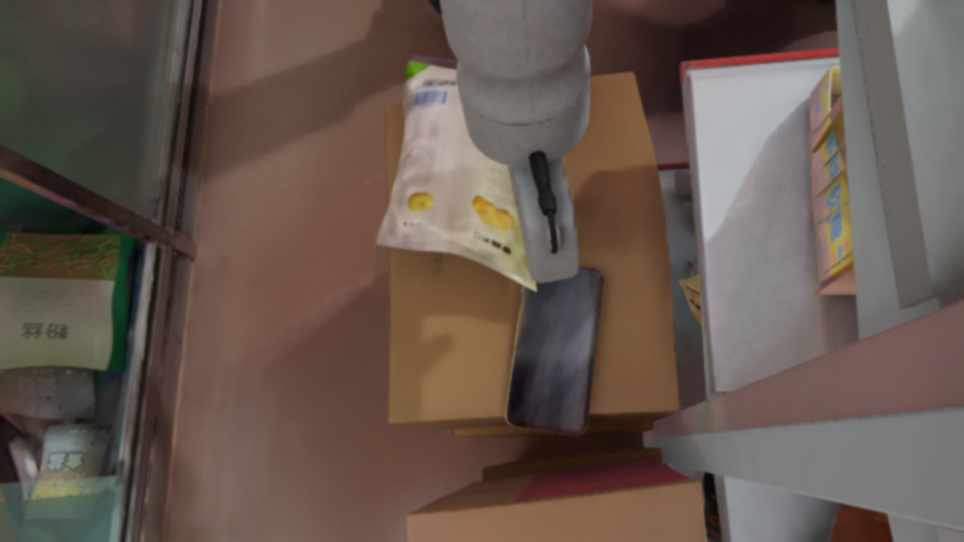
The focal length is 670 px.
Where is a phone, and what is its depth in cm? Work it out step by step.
Position in the image: (541, 395)
Edges: (514, 344), (594, 354)
Apparent span = √((594 - 514)² + (354 - 344)²) = 81 px
True span ≈ 7.9 cm
Depth = focal length × true span / apparent span = 670 × 7.9 / 81 = 65.3 cm
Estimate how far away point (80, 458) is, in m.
1.038
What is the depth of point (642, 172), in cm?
70.9
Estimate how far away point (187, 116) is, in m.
1.246
